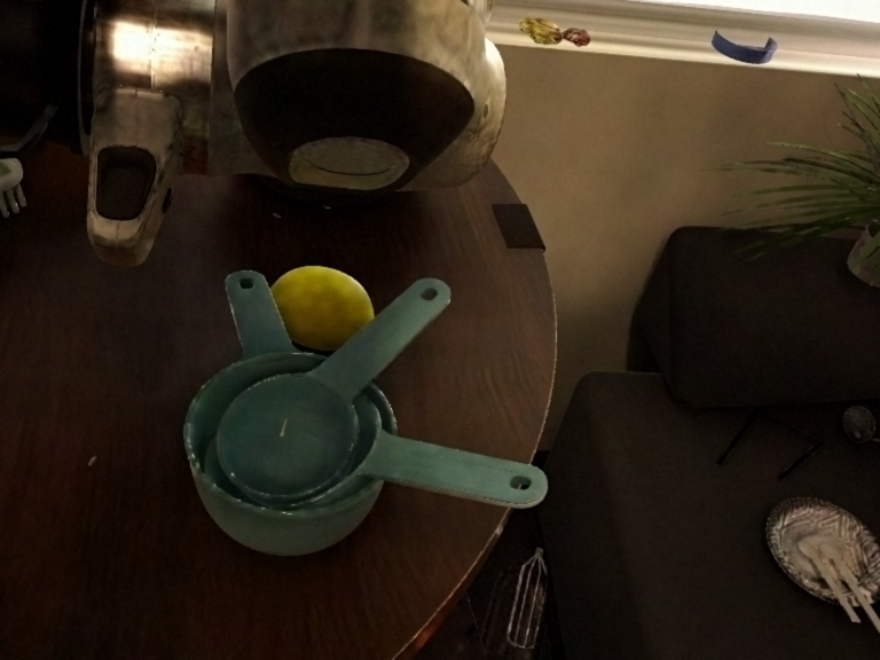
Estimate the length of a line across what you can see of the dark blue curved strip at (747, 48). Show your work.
True size ≈ 9.8 cm
Edge pixels: (712, 44), (775, 52)
Apparent size = √((775 − 712)² + (52 − 44)²) = 64 px
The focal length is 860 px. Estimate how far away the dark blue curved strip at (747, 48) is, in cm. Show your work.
Depth = focal length × true size / apparent size = 860 × 9.8 / 64 = 131.7 cm
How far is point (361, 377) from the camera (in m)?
0.393
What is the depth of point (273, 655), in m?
0.356
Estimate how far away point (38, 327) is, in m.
0.472
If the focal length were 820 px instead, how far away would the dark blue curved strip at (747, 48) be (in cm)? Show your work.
Depth = focal length × true size / apparent size = 820 × 9.8 / 64 = 125.6 cm
